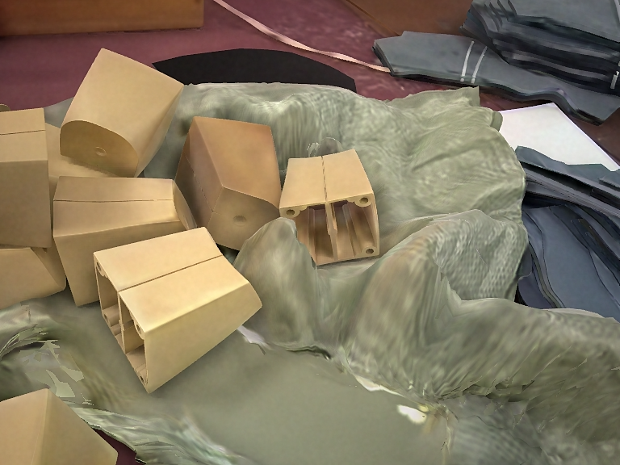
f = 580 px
Of the tapered hollow block seen at 319,195 and the surface at 189,2, nearest the camera position is the tapered hollow block seen at 319,195.
The distance separating the tapered hollow block seen at 319,195 and the surface at 239,98 is roughly 4.1 in.
The range from the camera to the beige block seen at 172,282 is 10.9 in.
Along the camera's viewing axis, the surface at 182,181 is 14.9 in out.
The surface at 239,98 appears at a camera distance of 15.5 in.
